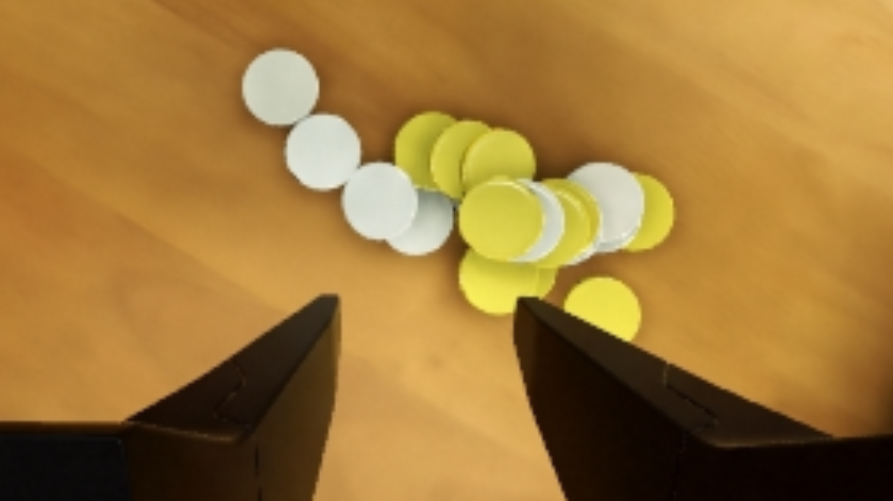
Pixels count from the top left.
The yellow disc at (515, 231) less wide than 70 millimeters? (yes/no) Yes.
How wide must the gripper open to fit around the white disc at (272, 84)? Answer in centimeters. I'd put it at 2.8 centimeters.
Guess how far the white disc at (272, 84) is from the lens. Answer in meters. Approximately 0.190 meters.
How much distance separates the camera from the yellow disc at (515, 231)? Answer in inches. The camera is 6.7 inches from the yellow disc at (515, 231).
